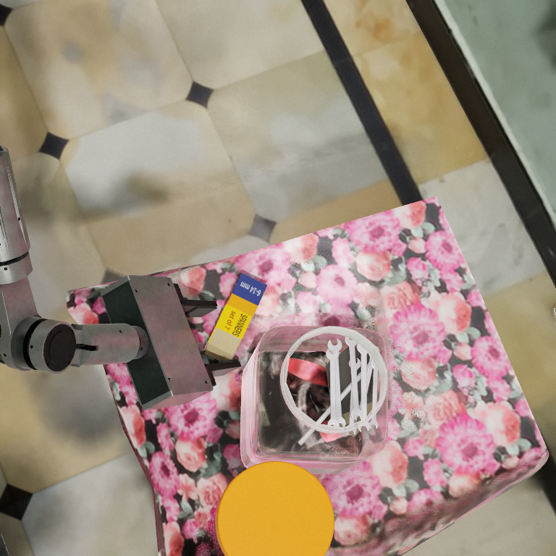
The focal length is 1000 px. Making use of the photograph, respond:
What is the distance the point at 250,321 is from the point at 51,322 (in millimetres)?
335

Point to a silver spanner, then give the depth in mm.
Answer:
(364, 381), 1072 mm

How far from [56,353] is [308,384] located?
31.0 centimetres

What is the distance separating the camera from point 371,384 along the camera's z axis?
108.0 centimetres

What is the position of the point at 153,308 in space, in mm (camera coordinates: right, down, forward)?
(-138, 33, 1099)

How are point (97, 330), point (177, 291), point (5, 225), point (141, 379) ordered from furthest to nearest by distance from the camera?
point (177, 291)
point (141, 379)
point (97, 330)
point (5, 225)

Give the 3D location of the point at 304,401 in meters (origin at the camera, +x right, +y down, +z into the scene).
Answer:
(0.030, 0.140, 1.132)

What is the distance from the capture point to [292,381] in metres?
1.158

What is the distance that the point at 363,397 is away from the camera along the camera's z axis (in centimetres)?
106.9

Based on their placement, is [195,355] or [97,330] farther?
[195,355]

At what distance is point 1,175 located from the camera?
2.931 ft

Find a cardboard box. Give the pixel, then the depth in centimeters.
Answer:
[231,336], 122.6 centimeters

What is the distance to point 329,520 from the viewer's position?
95.2 cm

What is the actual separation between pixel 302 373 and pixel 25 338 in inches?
12.38

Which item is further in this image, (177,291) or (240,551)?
(177,291)

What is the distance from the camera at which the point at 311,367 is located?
111.4cm

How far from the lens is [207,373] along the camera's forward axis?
113.2cm

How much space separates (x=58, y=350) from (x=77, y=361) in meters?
0.035

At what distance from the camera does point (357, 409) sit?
1.062m
